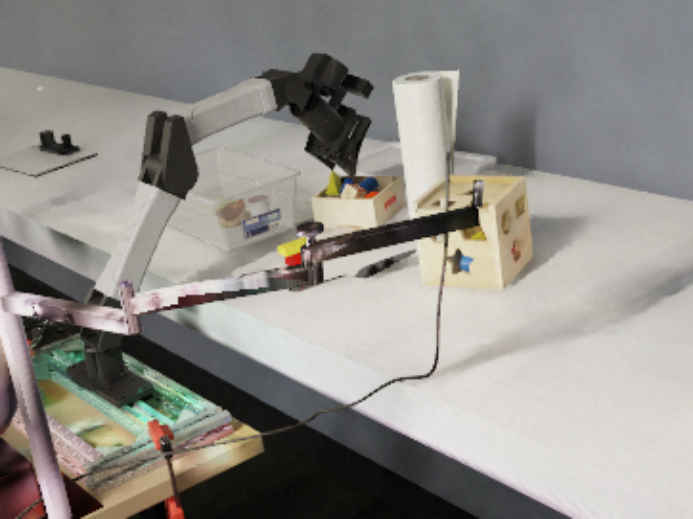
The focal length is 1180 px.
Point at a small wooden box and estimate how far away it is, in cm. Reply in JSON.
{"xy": [351, 219], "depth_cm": 223.3}
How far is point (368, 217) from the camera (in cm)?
221.1
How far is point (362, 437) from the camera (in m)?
3.286
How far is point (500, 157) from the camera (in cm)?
244.7
